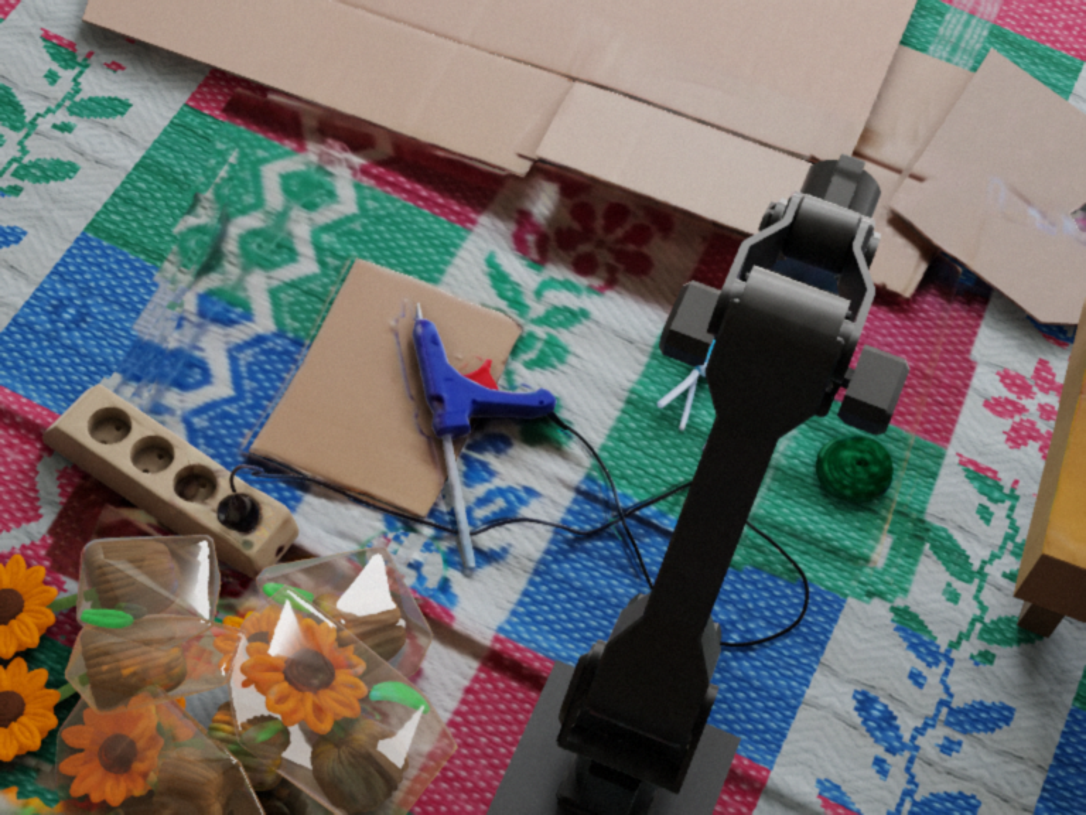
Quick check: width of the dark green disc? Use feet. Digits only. 0.2
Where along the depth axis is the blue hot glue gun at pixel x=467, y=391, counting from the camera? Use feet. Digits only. 5.5
